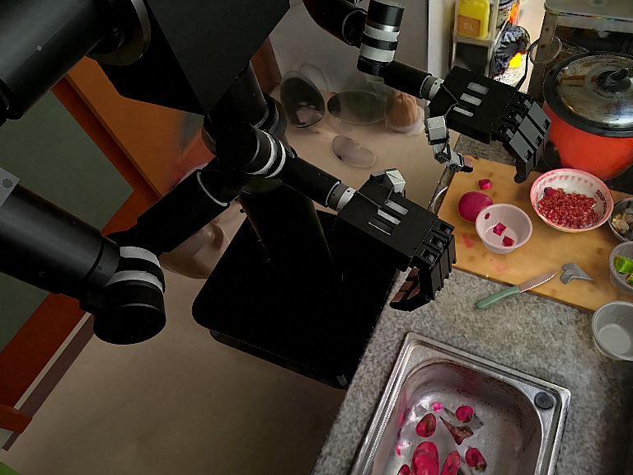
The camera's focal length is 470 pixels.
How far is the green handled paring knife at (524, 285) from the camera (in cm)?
105.2
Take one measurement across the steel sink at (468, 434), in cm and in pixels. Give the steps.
Physical span: about 35.1 cm
Endpoints: (379, 402), (556, 467)
Apparent span = sqrt((556 - 379)^2 + (467 - 402)^2) = 189 px
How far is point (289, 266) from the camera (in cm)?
131.4
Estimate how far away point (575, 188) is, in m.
1.17
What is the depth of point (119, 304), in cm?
66.8
